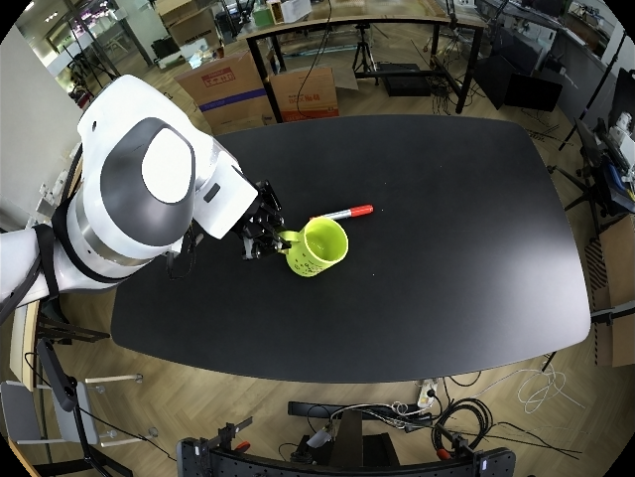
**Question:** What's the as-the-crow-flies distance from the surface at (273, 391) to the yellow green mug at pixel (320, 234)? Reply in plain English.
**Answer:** Looks like 969 millimeters.

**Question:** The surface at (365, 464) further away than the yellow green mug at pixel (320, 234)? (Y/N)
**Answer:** Y

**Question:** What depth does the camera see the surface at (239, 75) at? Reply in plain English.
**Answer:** 1342 millimeters from the camera.

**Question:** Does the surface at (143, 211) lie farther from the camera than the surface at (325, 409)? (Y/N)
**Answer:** N

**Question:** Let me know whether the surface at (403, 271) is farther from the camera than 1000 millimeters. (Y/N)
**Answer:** N

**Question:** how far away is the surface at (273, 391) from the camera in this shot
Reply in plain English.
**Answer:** The camera is 1077 millimeters from the surface at (273, 391).

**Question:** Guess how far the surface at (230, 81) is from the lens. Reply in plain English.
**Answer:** Depth: 1378 millimeters.

